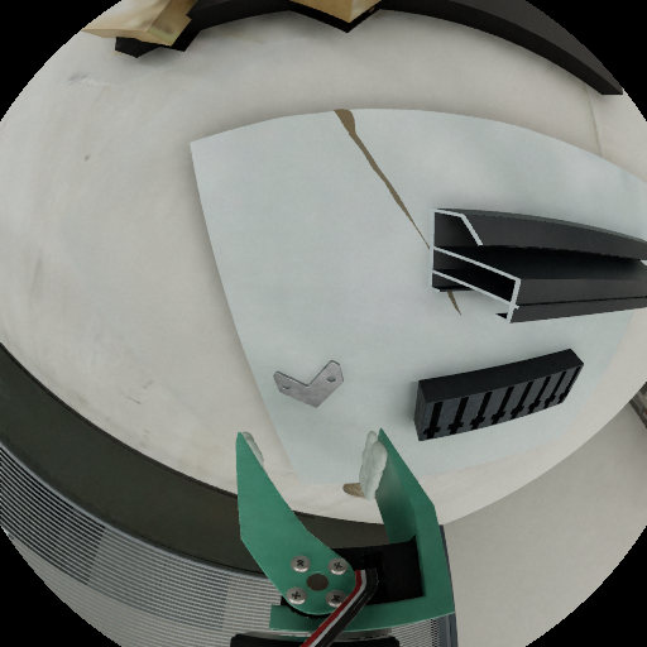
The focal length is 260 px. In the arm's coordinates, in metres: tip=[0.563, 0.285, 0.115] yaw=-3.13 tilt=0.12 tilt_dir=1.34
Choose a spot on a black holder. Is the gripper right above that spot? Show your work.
Black holder: at (488, 403)
Spot straight below the gripper: (328, 394)
Error right in the image ≈ 0.089 m
Error up in the image ≈ 0.007 m (as if seen from straight overhead; perspective puts the point's pixel below the landing spot)
Image right, in the arm's axes = (cos(yaw), sin(yaw)) = (cos(-3.13), sin(-3.13)) = (-1.000, -0.012)
Image up, in the arm's axes = (-sin(yaw), cos(yaw)) = (0.012, -1.000)
Move = error right × image right + error up × image up = 0.089 × (-1.000, -0.012) + 0.007 × (0.012, -1.000) = (-0.089, -0.008) m
New position = tip + move = (0.563, 0.285) + (-0.089, -0.008) = (0.474, 0.277) m
Length of the move = √((-0.089)² + (-0.008)²) = 0.089 m
Lined up (within 0.02 m)? 0.089 ≥ 0.02, so no
